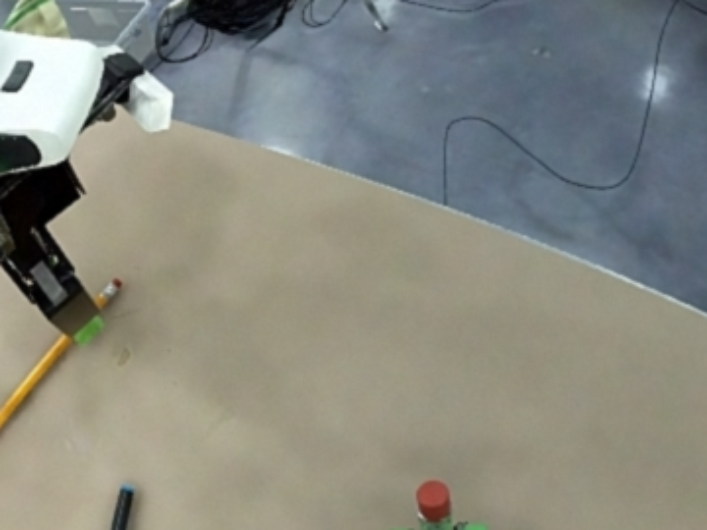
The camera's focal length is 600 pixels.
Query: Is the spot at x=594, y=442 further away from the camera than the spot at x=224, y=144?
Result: No.
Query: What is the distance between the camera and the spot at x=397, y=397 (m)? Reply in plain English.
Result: The camera is separated from the spot at x=397, y=397 by 0.355 meters.
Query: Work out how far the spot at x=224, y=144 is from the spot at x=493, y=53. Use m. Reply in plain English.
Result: The vector from the spot at x=224, y=144 to the spot at x=493, y=53 has a length of 1.374 meters.
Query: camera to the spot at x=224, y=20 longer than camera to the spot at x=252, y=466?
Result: Yes.
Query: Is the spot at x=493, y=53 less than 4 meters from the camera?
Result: Yes.
